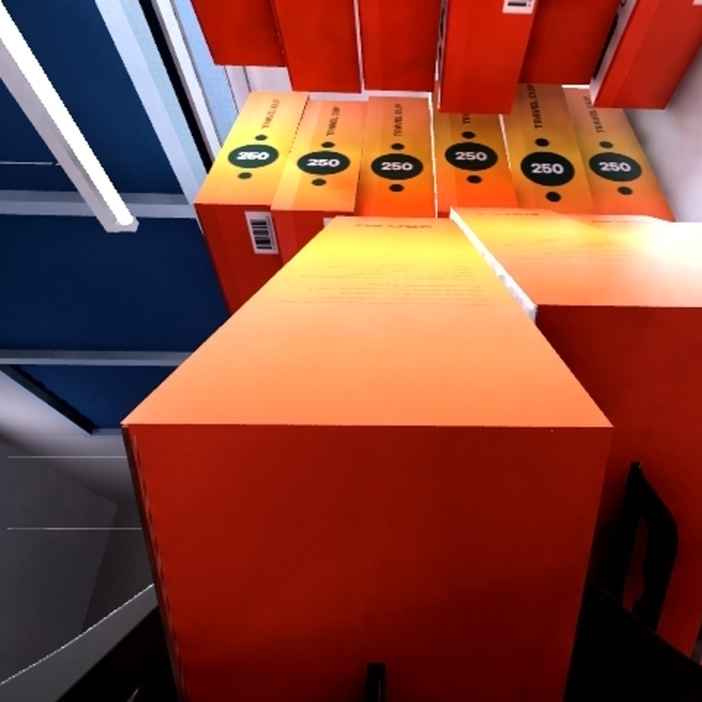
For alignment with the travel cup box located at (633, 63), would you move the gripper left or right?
Right

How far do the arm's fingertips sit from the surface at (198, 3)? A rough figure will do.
About 39 cm

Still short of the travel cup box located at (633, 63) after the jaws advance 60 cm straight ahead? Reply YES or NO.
NO

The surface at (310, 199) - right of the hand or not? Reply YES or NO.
NO

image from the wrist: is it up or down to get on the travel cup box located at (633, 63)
Up

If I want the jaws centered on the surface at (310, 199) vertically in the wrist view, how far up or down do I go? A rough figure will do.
Up by 5 cm

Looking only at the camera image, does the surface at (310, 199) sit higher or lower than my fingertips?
Higher

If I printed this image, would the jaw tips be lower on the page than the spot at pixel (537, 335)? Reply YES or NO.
YES

